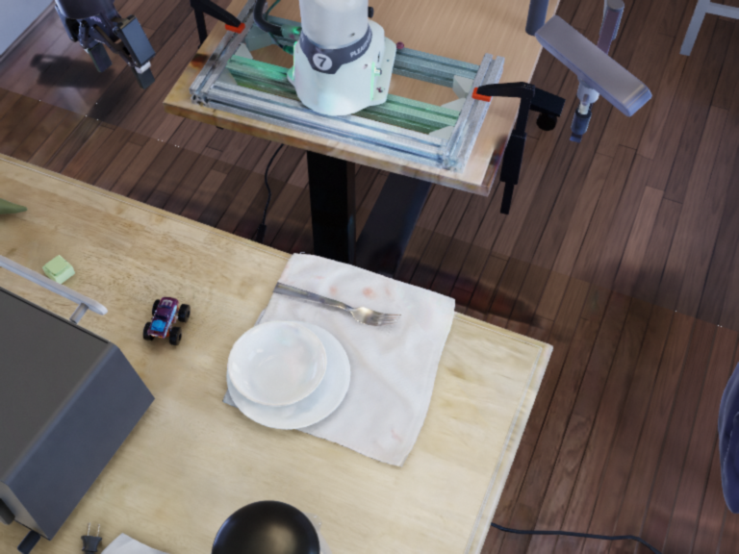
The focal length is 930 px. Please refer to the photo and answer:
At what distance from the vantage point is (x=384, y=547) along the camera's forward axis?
1.194m

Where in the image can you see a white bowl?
[283, 363]

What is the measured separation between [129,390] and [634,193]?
190.9cm

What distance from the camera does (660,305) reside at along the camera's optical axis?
250.2 cm

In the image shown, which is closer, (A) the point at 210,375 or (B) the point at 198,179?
(A) the point at 210,375

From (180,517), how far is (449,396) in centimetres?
40.1

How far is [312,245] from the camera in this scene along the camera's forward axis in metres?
2.609

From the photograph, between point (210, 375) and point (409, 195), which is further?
point (409, 195)

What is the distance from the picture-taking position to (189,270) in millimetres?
1442

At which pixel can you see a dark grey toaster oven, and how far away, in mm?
(83,420), 1125 mm

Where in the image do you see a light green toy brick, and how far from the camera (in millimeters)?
(61, 266), 1414 millimeters

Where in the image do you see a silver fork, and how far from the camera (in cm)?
(361,314), 139.0 cm

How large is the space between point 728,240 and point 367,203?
1026 mm

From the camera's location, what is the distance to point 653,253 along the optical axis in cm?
260.2

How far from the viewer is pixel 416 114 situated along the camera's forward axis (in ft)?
5.409

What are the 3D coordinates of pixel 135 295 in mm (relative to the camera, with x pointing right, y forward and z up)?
(-354, 1414, -28)

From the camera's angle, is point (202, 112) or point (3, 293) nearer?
point (3, 293)

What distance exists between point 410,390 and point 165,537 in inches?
15.07

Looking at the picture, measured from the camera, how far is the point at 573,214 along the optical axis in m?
2.680

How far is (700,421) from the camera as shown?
2.303m

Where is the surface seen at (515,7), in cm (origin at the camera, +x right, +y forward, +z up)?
(29.3, 187.8, 54.2)

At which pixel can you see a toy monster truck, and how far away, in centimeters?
[153,329], 133.1 centimeters
